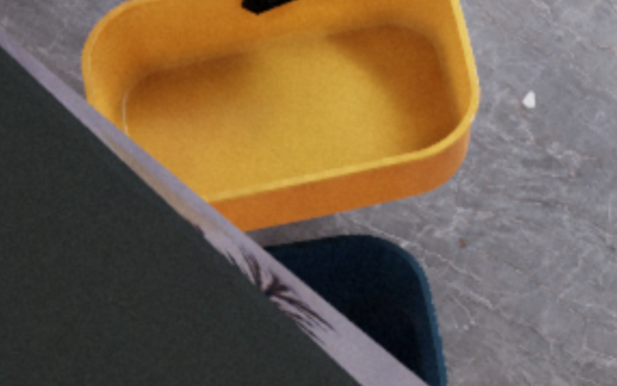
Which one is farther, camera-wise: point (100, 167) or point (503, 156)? point (503, 156)
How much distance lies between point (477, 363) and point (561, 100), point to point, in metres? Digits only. 0.21
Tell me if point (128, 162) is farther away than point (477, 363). no
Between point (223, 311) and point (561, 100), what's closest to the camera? point (223, 311)
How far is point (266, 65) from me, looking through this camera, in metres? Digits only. 3.23
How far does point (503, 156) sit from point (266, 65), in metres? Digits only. 0.19
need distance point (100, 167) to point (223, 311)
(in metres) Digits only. 0.09
